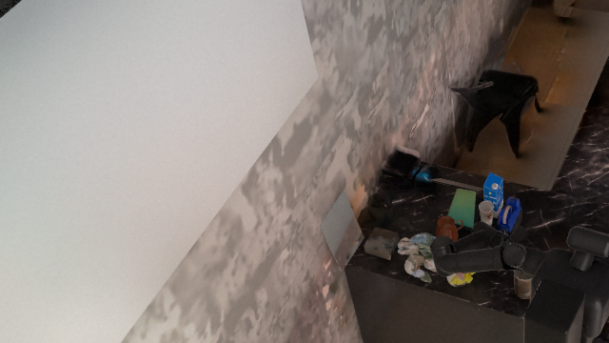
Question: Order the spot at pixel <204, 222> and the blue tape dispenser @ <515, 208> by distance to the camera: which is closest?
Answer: spot at pixel <204, 222>

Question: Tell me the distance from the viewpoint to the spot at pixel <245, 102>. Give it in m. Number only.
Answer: 2.68

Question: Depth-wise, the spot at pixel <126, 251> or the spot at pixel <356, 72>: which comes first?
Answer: spot at pixel <126, 251>

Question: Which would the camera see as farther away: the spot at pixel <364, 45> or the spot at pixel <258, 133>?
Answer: spot at pixel <364, 45>

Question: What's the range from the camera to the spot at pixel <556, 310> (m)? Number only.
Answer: 2.53

